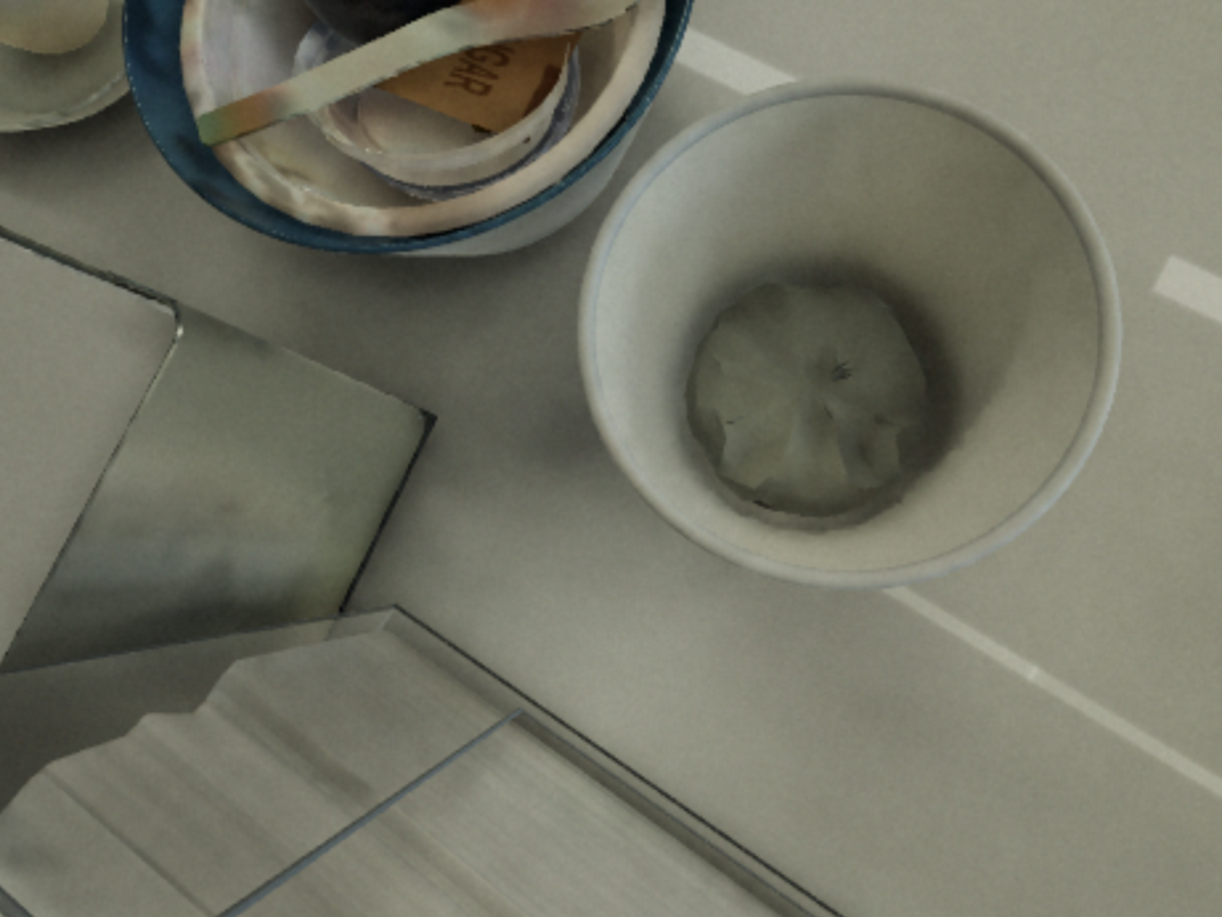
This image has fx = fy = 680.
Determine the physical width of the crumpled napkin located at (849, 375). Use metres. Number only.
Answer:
0.060
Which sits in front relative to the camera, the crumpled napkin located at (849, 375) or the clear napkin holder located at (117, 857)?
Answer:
clear napkin holder
